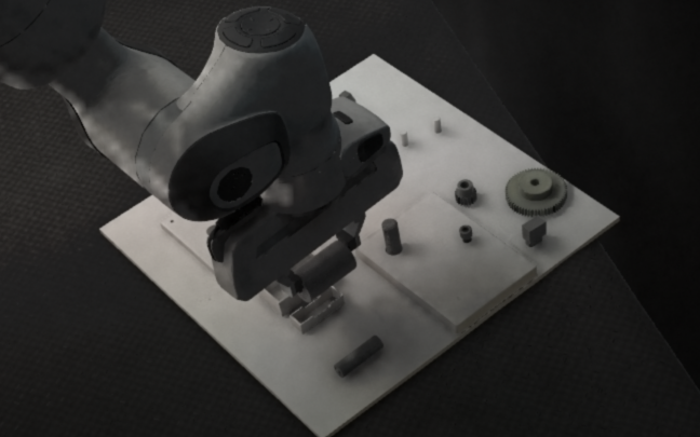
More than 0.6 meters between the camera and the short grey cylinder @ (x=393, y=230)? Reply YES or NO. YES
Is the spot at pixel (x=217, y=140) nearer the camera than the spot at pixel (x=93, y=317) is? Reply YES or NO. YES
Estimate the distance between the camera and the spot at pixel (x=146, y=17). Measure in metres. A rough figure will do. 1.8 meters
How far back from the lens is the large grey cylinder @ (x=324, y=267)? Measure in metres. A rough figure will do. 1.4 meters
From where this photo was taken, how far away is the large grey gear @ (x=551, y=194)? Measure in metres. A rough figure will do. 1.5 meters
